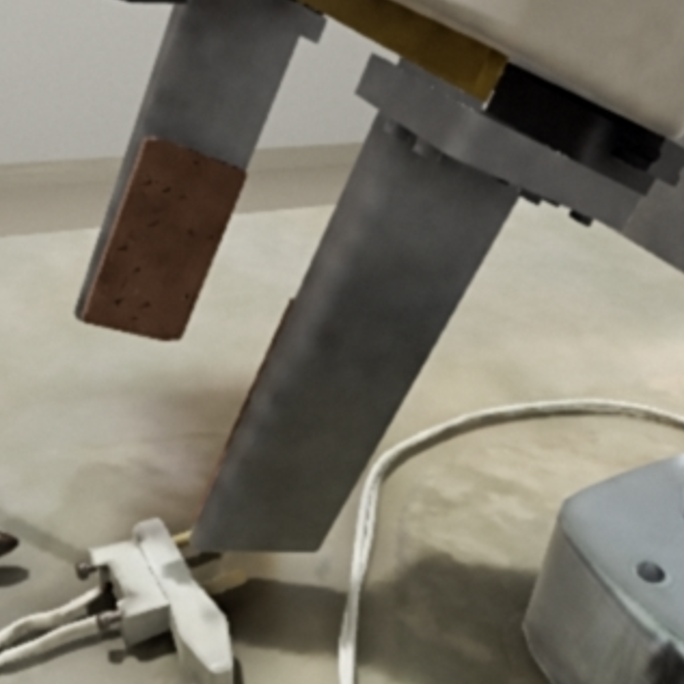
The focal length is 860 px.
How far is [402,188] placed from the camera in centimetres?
13.0

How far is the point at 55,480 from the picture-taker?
0.283m

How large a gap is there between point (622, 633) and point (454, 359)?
0.182 m

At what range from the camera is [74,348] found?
350 mm

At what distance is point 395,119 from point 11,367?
25.7 centimetres

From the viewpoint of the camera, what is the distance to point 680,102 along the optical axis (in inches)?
4.35

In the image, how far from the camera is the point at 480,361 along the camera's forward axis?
36.4 centimetres

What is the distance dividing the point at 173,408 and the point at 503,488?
12.2cm

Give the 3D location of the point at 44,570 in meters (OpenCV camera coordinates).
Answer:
(-0.082, 0.065, 0.249)

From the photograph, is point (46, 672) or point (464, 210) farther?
point (46, 672)

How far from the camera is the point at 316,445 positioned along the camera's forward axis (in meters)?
0.152

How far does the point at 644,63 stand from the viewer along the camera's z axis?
104 millimetres

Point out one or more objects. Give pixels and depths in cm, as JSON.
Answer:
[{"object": "white connector", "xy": [141, 613], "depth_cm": 22.2}]

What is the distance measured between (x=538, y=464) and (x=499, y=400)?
4.2 centimetres

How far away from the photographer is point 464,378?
351 millimetres

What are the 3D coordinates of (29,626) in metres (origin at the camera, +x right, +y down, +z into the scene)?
(-0.080, 0.074, 0.228)
